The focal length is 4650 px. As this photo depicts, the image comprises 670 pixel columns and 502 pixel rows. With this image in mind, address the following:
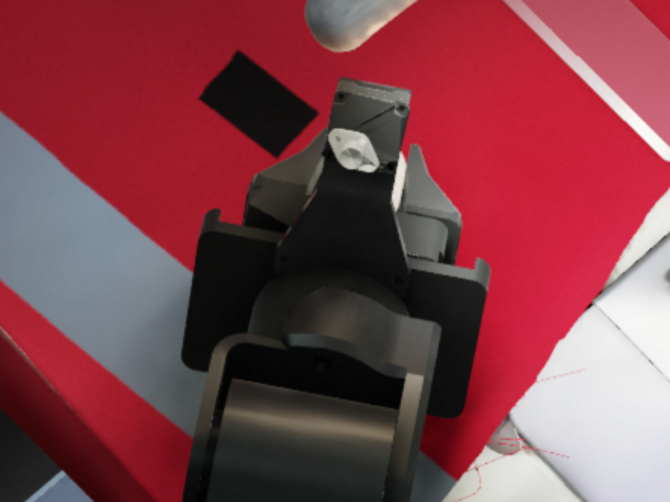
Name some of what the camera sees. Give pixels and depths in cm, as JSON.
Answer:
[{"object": "translucent pink strip", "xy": [648, 61], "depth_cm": 175.9}]

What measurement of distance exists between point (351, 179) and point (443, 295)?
0.192ft

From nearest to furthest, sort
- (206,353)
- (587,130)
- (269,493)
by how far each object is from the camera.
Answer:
(269,493) < (206,353) < (587,130)

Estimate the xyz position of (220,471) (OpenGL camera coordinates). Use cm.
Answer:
(-3.8, -7.3, -154.1)

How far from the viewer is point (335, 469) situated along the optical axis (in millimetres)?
1541

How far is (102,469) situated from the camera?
1.732 metres

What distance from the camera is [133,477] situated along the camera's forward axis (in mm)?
1710

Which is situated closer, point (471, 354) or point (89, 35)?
point (471, 354)

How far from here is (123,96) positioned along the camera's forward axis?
1754 millimetres

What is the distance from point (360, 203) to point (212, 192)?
0.533 feet

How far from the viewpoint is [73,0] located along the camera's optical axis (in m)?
1.766

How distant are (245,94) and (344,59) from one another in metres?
0.040

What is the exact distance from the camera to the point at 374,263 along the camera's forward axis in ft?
5.270

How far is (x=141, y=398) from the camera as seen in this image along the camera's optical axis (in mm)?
1718

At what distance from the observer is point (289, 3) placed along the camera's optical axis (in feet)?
5.798

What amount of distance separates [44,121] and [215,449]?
239 mm

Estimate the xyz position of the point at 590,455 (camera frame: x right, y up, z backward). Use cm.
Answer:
(9.4, -7.6, -171.3)
